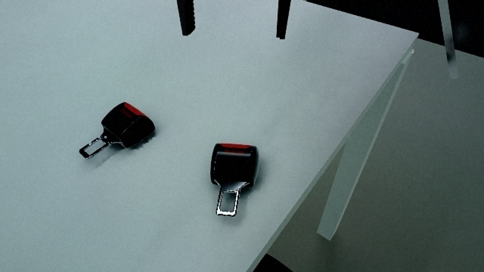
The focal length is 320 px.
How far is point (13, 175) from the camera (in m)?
0.373
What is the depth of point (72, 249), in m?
0.311
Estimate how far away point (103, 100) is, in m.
0.455
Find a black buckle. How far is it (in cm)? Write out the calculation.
Position in the image: (228, 169)
Edges: (210, 178), (254, 182)
Size in pixels = √((254 - 210)² + (182 - 178)²) = 44 px
Real size ≈ 4.8 cm
Depth = focal length × real size / size in pixels = 320 × 4.8 / 44 = 34.9 cm
